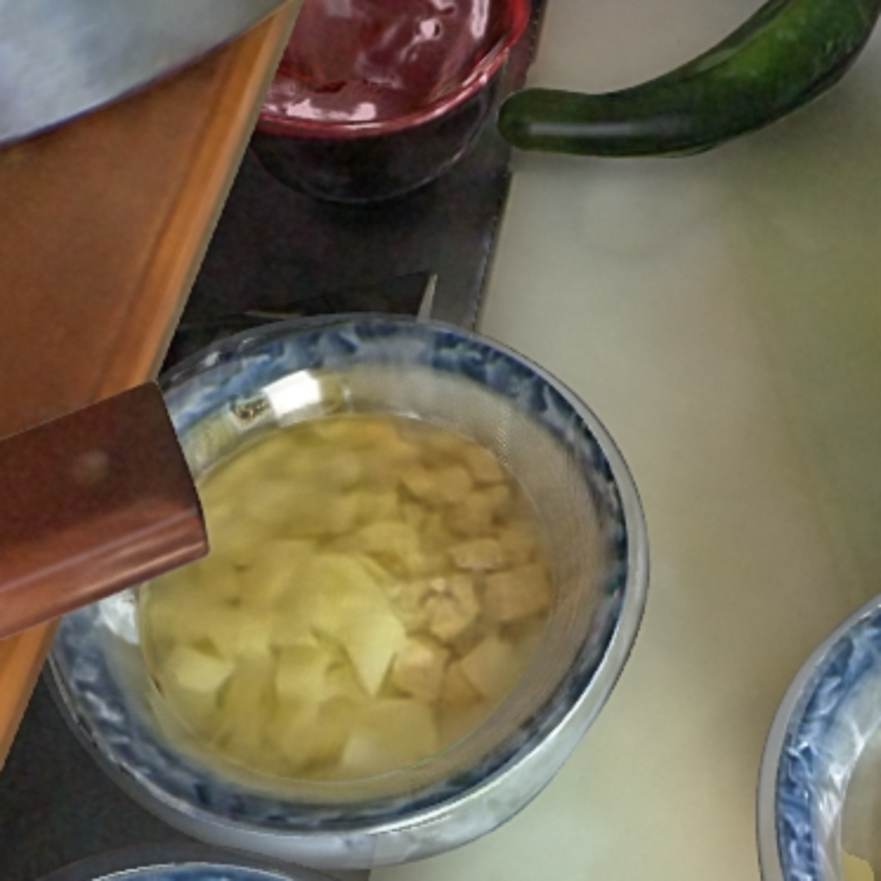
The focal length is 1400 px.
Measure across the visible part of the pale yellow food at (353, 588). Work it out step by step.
True size ≈ 15.3 cm
Edge pixels: (255, 769), (442, 427)
Size in pixels = √((442 - 255)² + (769 - 427)²) = 390 px
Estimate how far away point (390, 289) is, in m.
0.601
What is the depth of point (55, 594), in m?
0.218
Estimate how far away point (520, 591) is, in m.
0.510
